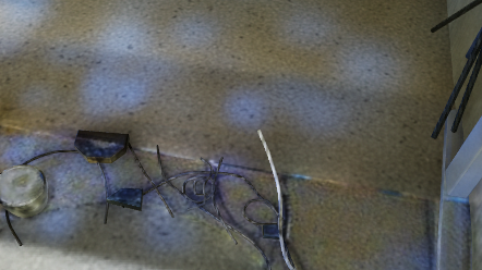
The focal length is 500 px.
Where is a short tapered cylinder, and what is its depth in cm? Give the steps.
Location: (14, 193)
Opposite edges: (20, 164), (20, 216)
Size in the image = 216 - 164 = 52 px
True size ≈ 12.4 cm
Distance from the camera = focal length * true size / size in the image = 500 * 12.4 / 52 = 119.2 cm
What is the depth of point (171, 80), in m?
1.46
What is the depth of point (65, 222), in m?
1.18
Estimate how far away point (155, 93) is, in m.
1.43
